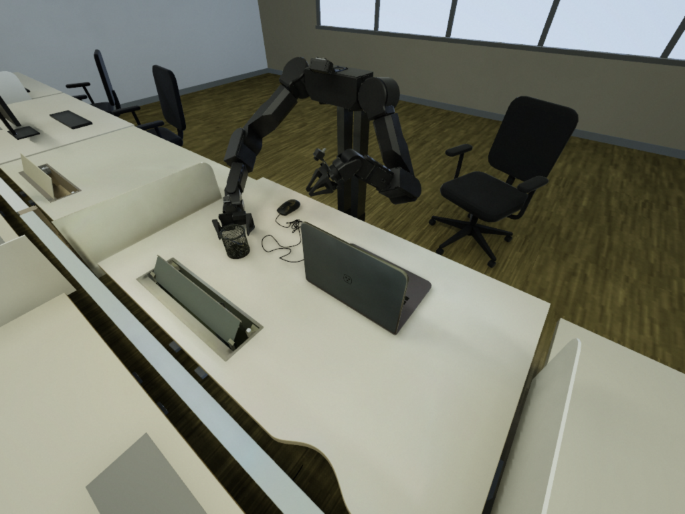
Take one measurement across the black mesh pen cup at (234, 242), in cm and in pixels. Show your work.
Real size ~ 12.8 cm
Endpoints: (229, 224), (240, 258)
Size in the image = sqrt((240 - 229)**2 + (258 - 224)**2) = 36 px
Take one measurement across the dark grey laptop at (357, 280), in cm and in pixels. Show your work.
Real size ~ 38.2 cm
Endpoints: (303, 254), (415, 309)
Size in the image = sqrt((415 - 303)**2 + (309 - 254)**2) = 125 px
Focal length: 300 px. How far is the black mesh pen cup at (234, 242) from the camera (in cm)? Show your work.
Distance = focal length * real size / size in the image = 300 * 12.8 / 36 = 106.7 cm
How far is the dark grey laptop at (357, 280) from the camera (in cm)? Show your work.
Distance = focal length * real size / size in the image = 300 * 38.2 / 125 = 91.7 cm
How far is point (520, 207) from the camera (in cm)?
203.9
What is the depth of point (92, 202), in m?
1.453
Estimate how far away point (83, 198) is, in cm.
147.9
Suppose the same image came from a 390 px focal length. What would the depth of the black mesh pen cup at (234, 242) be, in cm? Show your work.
Distance = focal length * real size / size in the image = 390 * 12.8 / 36 = 138.7 cm
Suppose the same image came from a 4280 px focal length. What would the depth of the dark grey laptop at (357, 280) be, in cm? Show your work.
Distance = focal length * real size / size in the image = 4280 * 38.2 / 125 = 1308.0 cm
